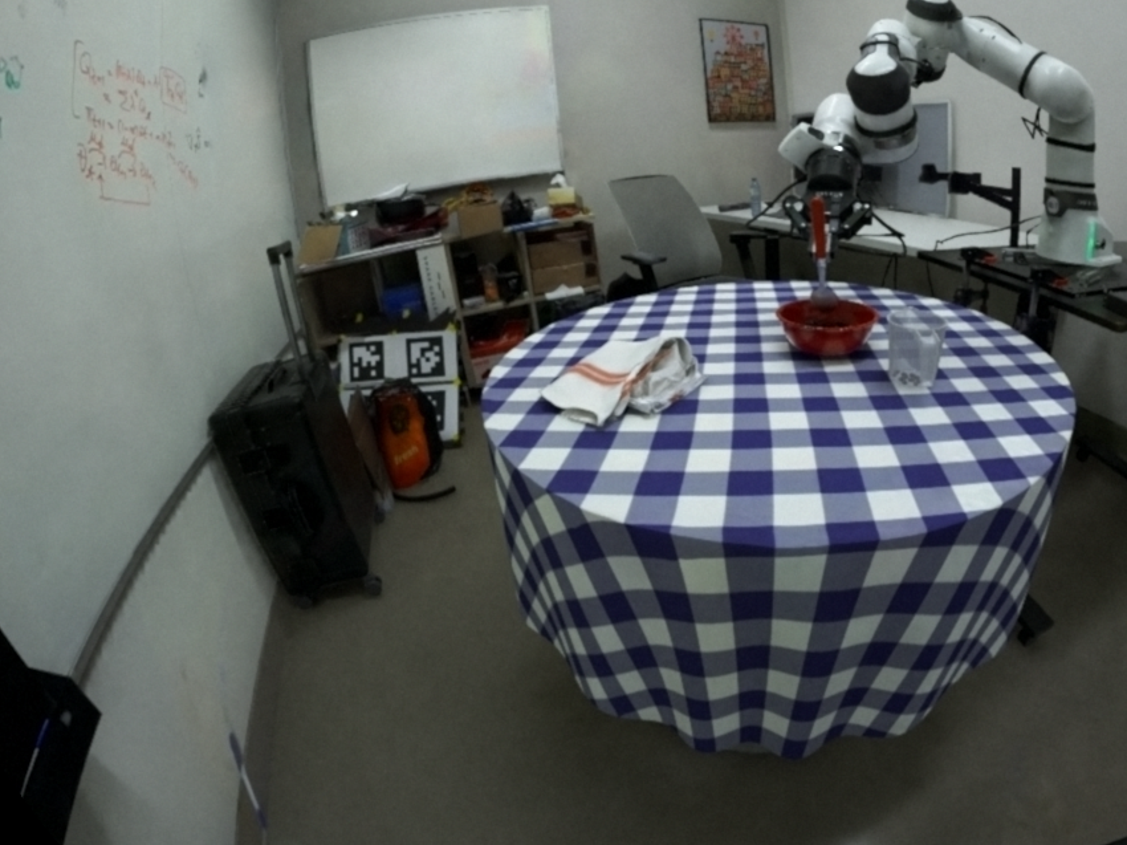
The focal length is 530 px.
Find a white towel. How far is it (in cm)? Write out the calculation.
Pixel: (625, 372)
Opposite edges: (570, 417), (687, 342)
Span in the image = √((687 − 570)² + (417 − 342)²) = 139 px
Actual span ≈ 18.2 cm
Depth = focal length × actual span ÷ span in the image = 530 × 18.2 ÷ 139 = 69.4 cm
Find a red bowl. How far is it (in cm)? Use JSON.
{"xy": [863, 329], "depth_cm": 71.2}
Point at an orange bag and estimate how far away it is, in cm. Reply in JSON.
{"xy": [410, 426], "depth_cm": 172.2}
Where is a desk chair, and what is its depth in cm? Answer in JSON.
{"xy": [662, 206], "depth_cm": 238.5}
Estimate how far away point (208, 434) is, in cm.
98.8
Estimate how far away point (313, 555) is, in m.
1.16
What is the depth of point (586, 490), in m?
0.49
